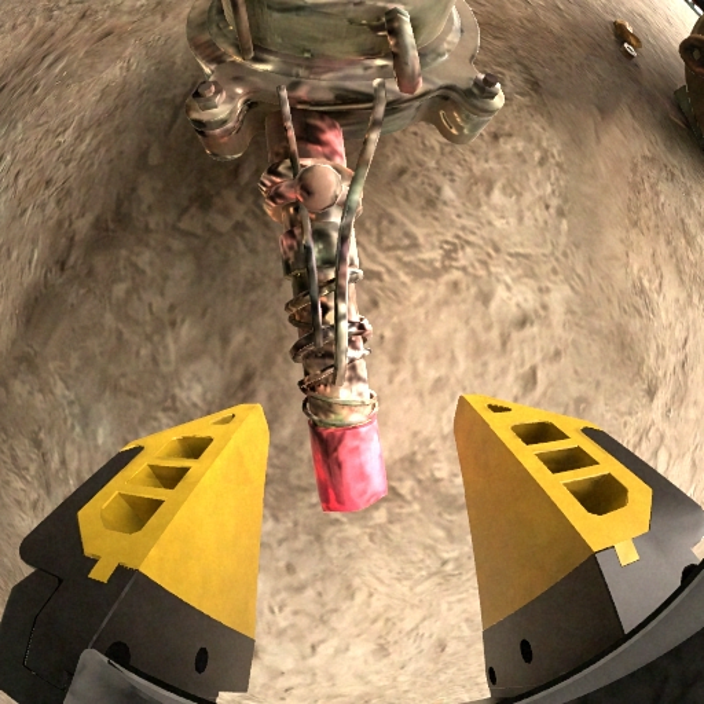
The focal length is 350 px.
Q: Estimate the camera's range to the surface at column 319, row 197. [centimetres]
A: about 11.3cm
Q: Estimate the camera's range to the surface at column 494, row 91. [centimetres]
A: about 11.5cm
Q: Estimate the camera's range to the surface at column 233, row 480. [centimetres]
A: about 7.1cm
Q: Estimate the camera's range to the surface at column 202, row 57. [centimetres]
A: about 10.6cm
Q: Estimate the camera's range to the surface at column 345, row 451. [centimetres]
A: about 13.2cm
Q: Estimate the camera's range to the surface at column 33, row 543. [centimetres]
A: about 3.3cm
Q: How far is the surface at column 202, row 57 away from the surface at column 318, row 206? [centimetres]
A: about 9.6cm
